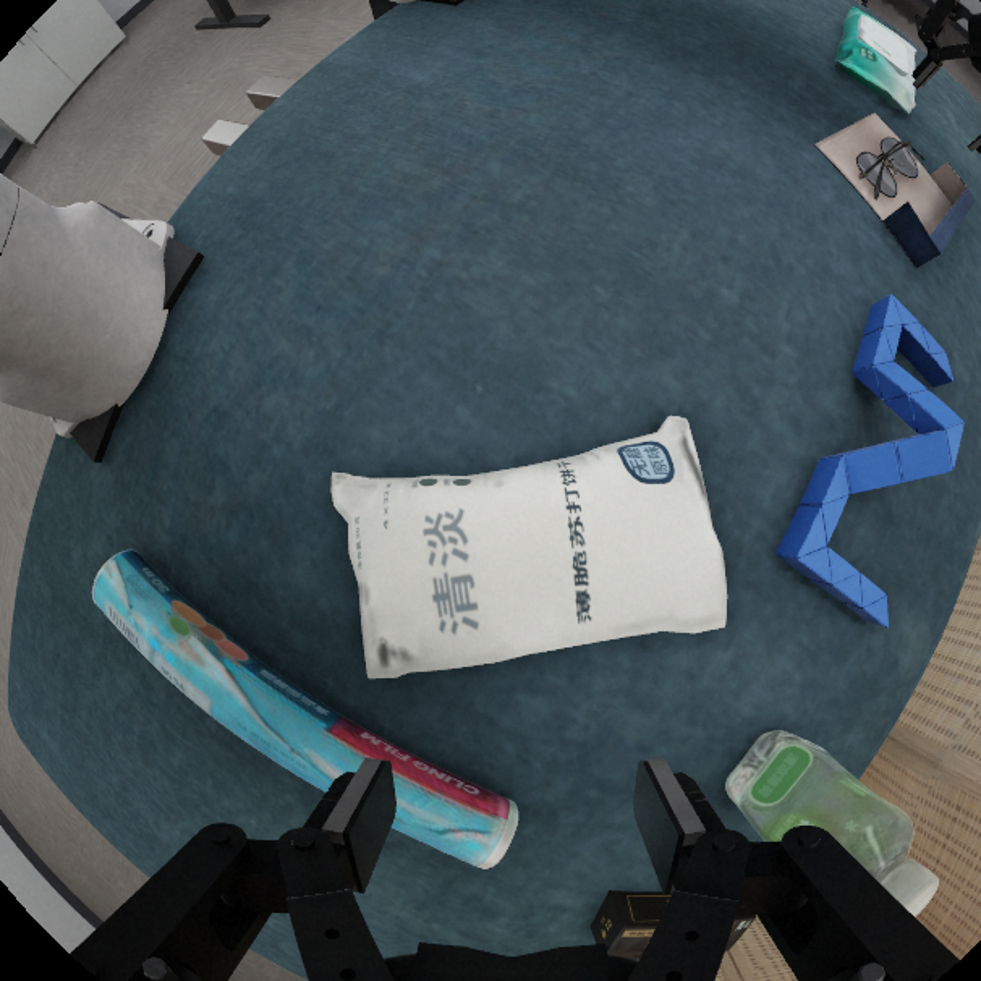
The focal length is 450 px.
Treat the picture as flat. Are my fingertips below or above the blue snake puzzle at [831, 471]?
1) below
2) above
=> 1)
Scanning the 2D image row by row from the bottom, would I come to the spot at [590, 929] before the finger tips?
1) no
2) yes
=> 2)
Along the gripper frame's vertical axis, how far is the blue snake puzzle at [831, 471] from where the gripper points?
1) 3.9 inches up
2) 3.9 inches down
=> 1)
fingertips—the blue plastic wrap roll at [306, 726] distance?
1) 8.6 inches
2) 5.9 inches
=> 2)
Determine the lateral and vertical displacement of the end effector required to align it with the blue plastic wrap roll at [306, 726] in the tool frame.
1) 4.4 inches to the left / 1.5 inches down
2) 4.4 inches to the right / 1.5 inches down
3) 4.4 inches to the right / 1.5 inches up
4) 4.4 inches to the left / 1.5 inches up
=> 1)
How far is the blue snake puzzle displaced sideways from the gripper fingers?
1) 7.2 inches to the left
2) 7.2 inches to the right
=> 2)
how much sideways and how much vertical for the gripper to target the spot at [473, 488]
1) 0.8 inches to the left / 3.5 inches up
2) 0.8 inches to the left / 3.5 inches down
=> 1)
